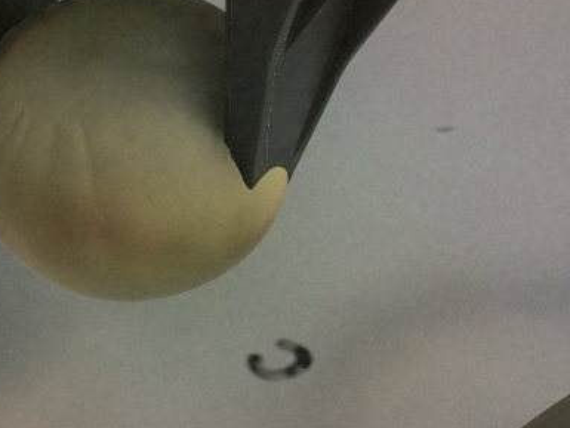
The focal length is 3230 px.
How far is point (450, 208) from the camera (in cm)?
60.1
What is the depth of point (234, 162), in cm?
48.8
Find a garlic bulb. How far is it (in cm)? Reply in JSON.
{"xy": [86, 131], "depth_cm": 48.6}
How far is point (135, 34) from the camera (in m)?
0.494
